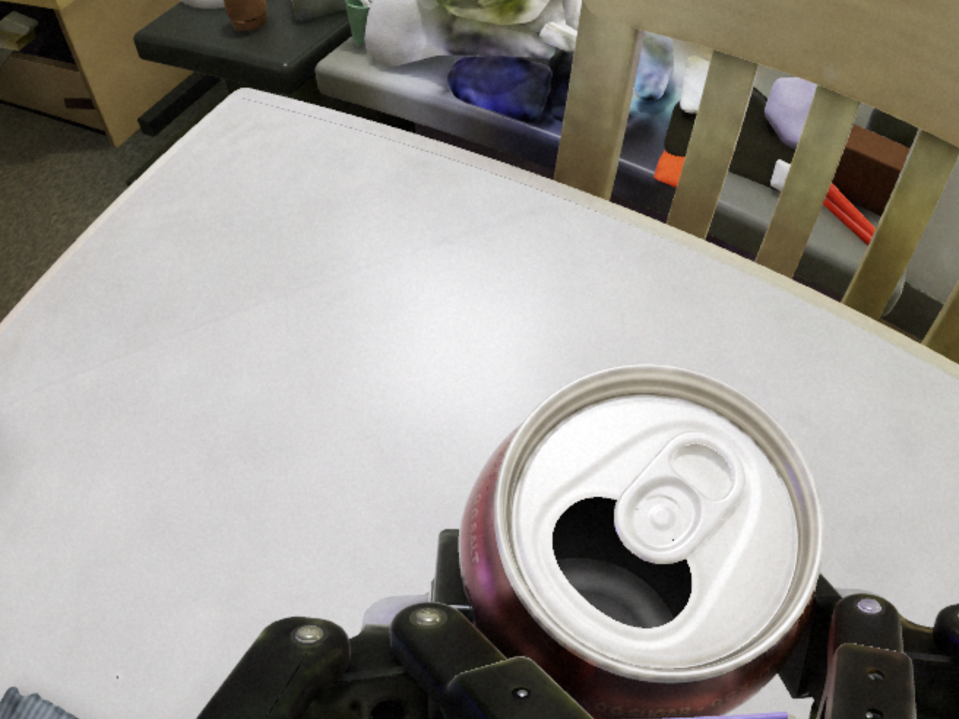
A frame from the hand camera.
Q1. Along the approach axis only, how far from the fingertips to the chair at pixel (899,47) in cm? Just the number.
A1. 20.3

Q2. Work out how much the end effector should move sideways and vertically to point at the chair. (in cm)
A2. right 18.4; up 17.8

